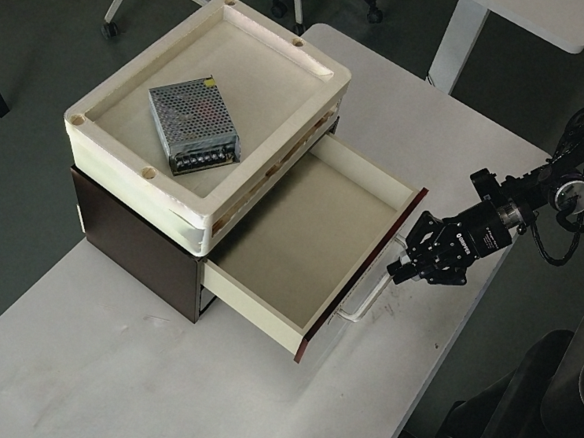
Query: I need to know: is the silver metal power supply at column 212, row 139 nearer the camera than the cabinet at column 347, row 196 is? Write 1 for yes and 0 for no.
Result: 1
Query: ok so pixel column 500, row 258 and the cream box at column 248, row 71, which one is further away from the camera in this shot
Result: pixel column 500, row 258
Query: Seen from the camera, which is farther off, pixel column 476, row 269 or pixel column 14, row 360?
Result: pixel column 476, row 269
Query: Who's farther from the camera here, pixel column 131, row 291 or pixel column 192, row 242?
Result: pixel column 131, row 291
